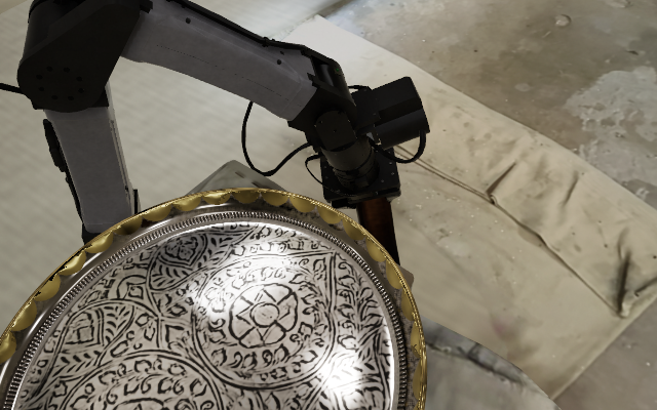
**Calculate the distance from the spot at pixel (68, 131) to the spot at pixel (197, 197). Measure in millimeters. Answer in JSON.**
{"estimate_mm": 154}

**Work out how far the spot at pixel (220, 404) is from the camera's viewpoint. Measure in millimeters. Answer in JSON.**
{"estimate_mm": 356}

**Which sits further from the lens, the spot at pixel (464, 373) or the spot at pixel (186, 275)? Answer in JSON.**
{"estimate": "spot at pixel (186, 275)"}

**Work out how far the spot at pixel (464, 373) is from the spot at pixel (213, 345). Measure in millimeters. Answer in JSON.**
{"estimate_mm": 176}

